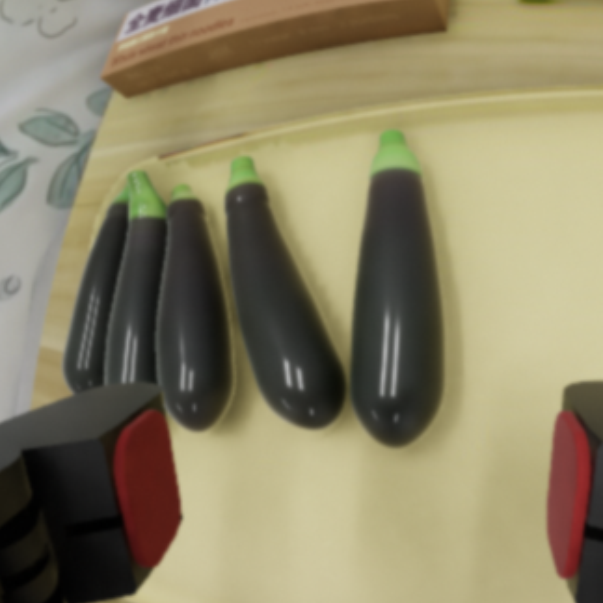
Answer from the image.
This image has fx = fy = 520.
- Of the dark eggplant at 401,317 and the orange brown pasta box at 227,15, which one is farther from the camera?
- The orange brown pasta box sits farther back.
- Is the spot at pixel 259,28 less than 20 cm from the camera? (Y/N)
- N.
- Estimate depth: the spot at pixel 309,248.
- Close to 29.4 cm.
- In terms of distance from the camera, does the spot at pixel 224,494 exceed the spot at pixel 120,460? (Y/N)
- Y.
